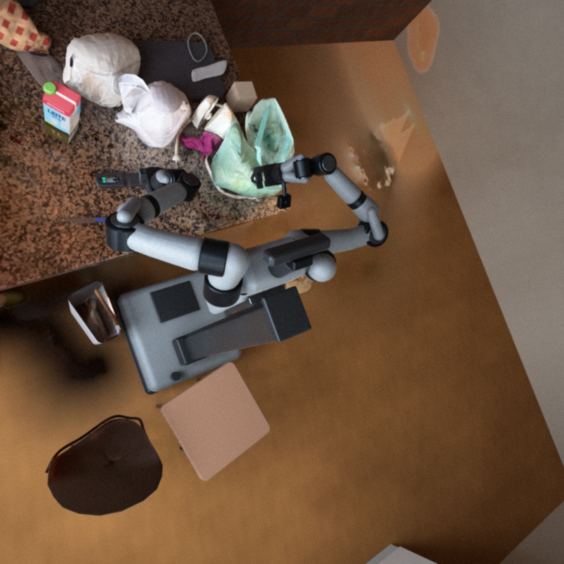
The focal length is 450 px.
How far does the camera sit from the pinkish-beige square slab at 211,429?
approximately 183 cm

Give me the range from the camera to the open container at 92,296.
approximately 214 cm

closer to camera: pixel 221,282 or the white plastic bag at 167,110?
pixel 221,282

